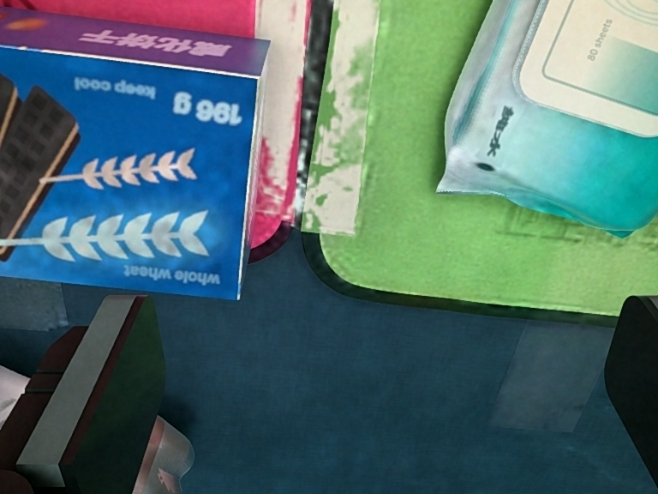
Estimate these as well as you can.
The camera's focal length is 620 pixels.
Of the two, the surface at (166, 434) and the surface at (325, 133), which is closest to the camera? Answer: The surface at (325, 133)
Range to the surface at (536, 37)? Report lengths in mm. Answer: 211 mm
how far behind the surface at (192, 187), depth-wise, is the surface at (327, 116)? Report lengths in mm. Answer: 42 mm
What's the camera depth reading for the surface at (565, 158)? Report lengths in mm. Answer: 240 mm
